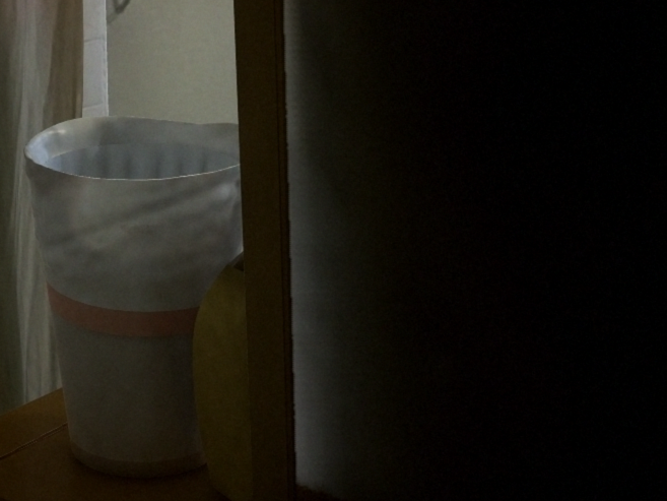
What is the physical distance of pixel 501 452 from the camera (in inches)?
47.74

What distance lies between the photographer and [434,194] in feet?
3.834

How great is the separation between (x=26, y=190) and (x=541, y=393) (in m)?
1.324

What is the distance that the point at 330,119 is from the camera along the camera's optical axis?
3.946ft

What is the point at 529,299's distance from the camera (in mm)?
1149

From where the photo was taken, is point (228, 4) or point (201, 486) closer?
point (201, 486)

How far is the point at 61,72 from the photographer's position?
7.621 ft

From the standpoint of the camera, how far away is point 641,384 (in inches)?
43.97

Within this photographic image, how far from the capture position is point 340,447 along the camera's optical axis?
51.66 inches

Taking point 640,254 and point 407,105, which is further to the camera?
point 407,105

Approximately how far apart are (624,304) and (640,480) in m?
0.144

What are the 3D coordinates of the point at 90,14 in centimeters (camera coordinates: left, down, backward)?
(40.5, -39.4, -247.4)

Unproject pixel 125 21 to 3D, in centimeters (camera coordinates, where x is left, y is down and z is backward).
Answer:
(36.2, -39.7, -257.6)

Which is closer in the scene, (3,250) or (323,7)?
(323,7)

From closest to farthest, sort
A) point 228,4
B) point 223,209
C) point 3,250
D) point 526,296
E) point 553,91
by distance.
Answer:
point 553,91 < point 526,296 < point 223,209 < point 3,250 < point 228,4

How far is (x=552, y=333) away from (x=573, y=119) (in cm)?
17.4

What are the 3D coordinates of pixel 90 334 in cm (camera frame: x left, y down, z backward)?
(23.9, 8.3, -145.9)

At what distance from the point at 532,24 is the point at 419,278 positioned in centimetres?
23.9

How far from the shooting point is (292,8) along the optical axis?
3.900ft

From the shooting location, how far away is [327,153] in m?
1.216

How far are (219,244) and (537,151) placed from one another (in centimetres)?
44.0

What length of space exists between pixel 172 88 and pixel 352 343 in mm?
1533

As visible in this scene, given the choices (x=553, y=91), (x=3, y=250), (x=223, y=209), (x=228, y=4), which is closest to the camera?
(x=553, y=91)
